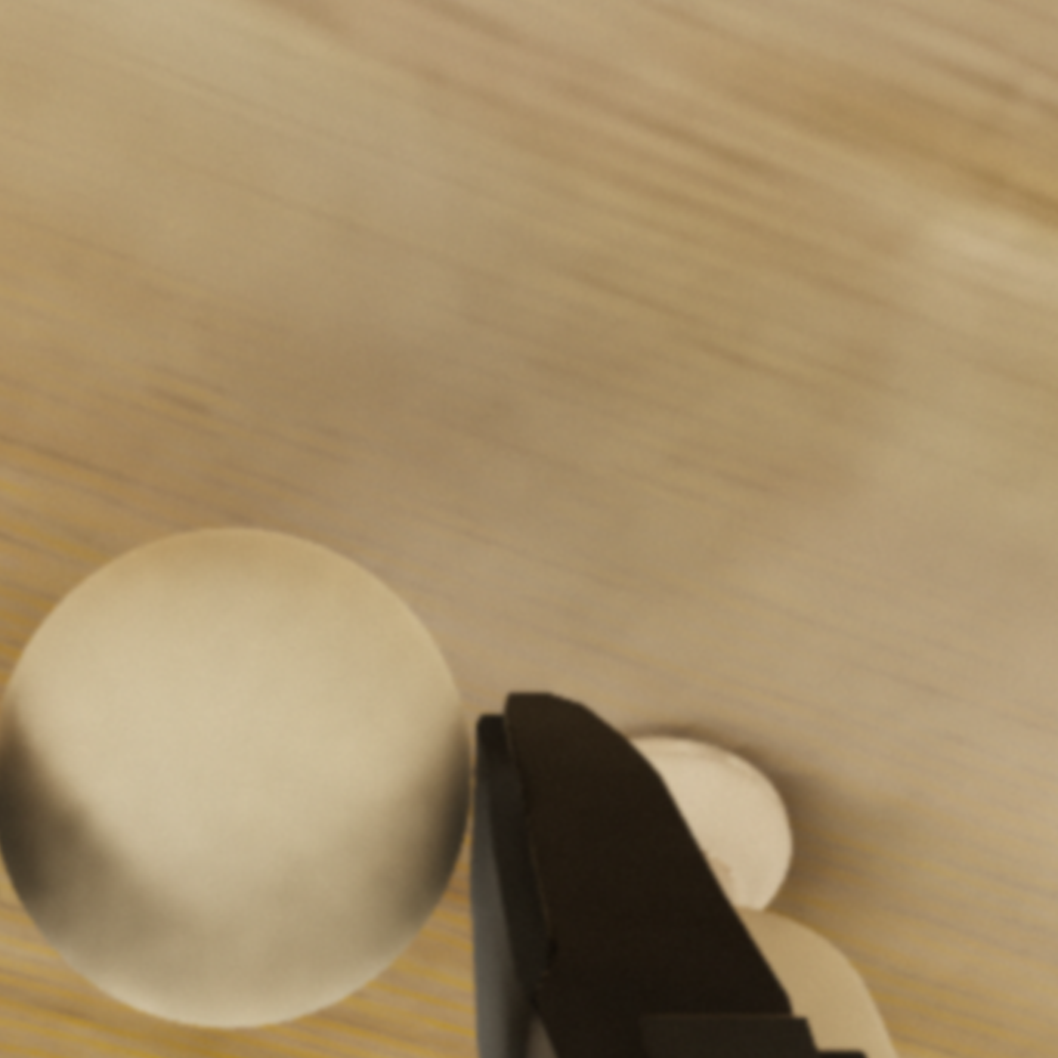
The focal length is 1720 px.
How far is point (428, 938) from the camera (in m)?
0.258
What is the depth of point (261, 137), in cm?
19.3
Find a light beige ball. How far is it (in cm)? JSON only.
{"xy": [326, 747], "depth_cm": 13.0}
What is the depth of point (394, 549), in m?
0.221
